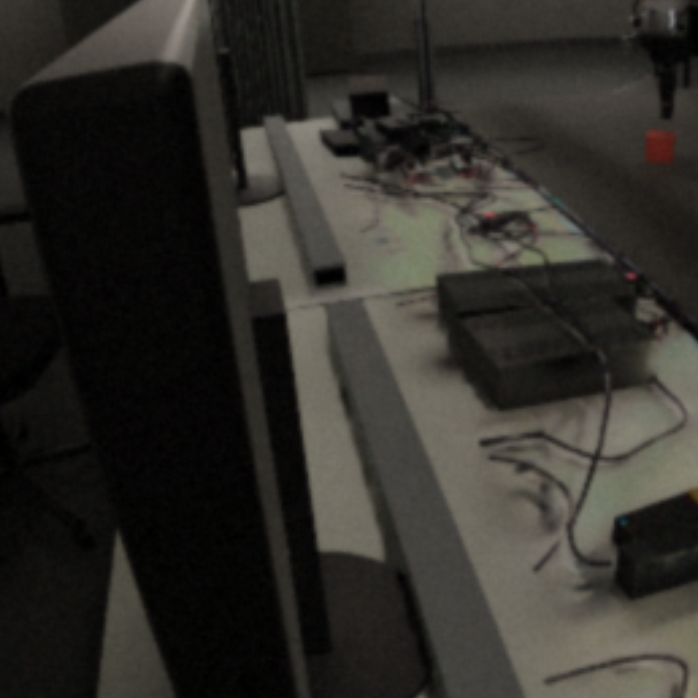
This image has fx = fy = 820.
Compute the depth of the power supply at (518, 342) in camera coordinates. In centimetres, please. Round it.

~89 cm

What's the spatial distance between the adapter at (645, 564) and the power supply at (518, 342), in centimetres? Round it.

~35 cm

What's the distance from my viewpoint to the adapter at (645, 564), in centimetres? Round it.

~59 cm

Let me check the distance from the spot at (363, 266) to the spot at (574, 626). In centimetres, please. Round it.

~76 cm

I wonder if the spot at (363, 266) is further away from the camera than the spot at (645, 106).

nope

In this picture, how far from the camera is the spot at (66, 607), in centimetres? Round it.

~164 cm

